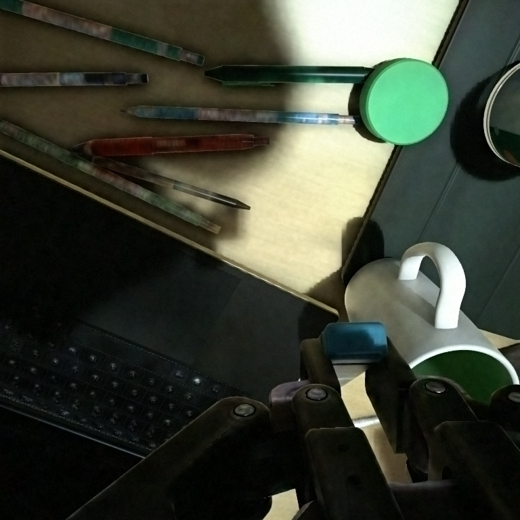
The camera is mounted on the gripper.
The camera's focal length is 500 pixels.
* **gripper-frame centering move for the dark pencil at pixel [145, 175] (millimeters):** left 116; up 47
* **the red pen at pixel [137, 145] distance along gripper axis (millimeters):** 240
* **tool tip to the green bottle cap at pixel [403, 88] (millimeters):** 257
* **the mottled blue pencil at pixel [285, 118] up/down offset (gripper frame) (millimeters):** up 90
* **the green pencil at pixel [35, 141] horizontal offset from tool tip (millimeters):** left 197
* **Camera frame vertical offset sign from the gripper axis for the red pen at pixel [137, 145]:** up
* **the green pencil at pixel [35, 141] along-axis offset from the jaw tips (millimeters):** 241
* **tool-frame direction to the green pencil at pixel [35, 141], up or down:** up
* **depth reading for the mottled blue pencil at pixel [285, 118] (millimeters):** 388
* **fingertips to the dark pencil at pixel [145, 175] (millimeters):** 279
